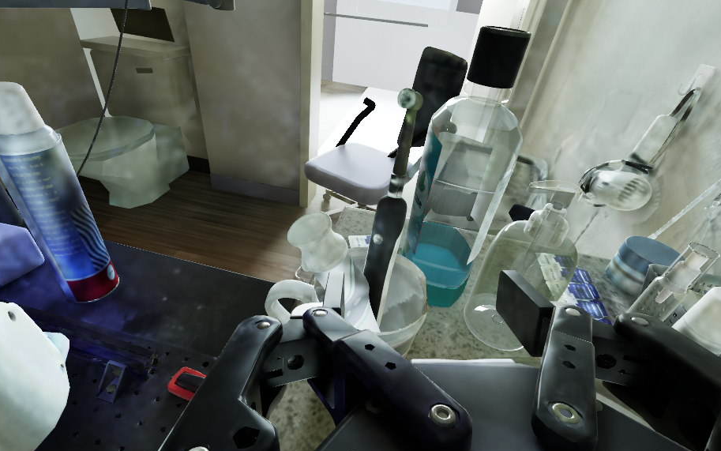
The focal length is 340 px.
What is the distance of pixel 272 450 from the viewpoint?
68mm

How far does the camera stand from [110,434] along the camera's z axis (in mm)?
332

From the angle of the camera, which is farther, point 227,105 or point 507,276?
point 227,105

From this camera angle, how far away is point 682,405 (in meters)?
0.09

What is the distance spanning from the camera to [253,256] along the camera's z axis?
163.6 cm

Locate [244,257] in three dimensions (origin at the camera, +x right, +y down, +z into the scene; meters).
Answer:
(-0.556, 0.157, 1.620)

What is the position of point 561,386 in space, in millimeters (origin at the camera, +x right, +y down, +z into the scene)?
(46, 37, 78)

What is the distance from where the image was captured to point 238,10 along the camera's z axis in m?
1.54

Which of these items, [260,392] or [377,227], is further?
[377,227]

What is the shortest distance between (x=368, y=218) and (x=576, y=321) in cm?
42.0

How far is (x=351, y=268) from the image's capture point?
24.6 centimetres

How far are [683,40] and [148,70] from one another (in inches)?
77.77

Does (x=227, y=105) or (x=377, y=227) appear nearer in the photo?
(x=377, y=227)

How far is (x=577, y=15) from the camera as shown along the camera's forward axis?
4.007ft

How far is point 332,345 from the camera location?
9.8 centimetres

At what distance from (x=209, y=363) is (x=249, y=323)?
352mm

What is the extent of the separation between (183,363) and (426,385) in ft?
1.36
